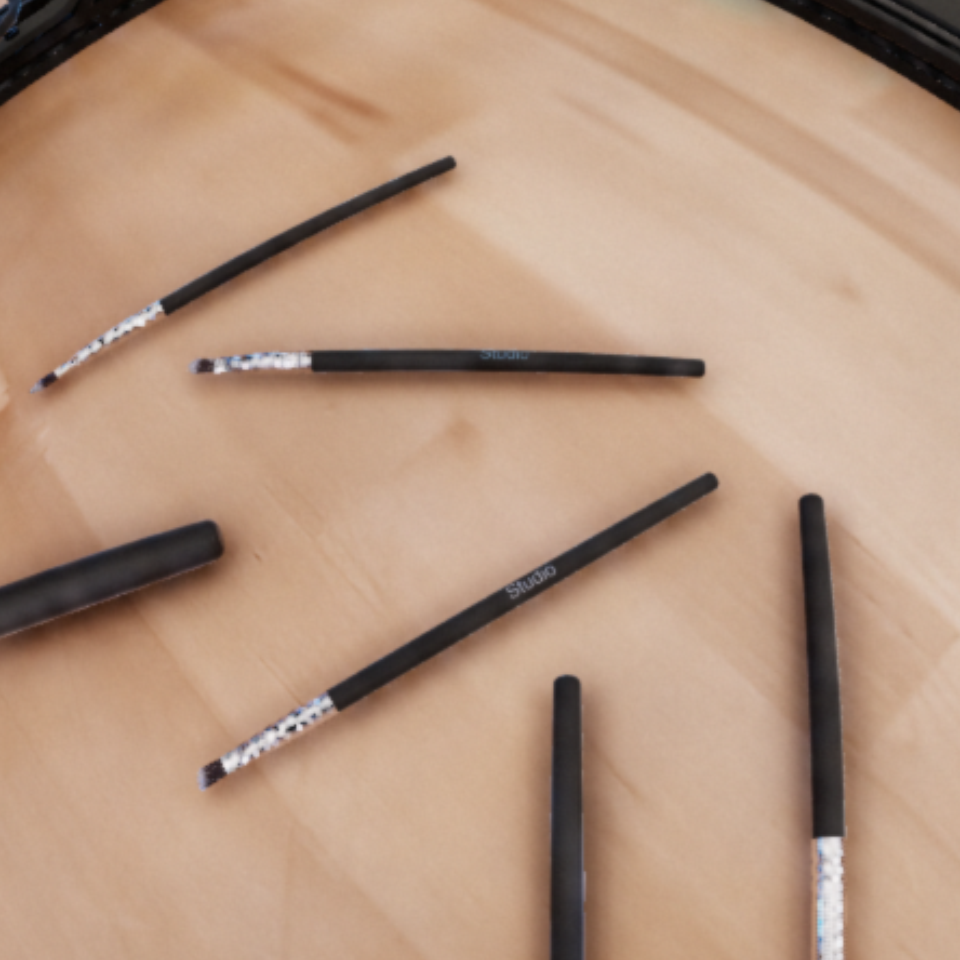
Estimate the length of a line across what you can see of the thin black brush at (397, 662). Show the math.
Real span ≈ 14.2 cm
Opposite edges: (199, 780), (715, 475)
Span in pixels = √((715 - 199)² + (780 - 475)²) = 599 px
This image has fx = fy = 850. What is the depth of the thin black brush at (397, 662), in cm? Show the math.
Depth = focal length · real span / span in pixels = 850 · 14.2 / 599 = 20.2 cm
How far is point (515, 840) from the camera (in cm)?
17.9
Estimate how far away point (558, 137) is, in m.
0.257
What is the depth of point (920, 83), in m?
0.272
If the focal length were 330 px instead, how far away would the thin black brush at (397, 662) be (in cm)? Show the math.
Depth = focal length · real span / span in pixels = 330 · 14.2 / 599 = 7.8 cm
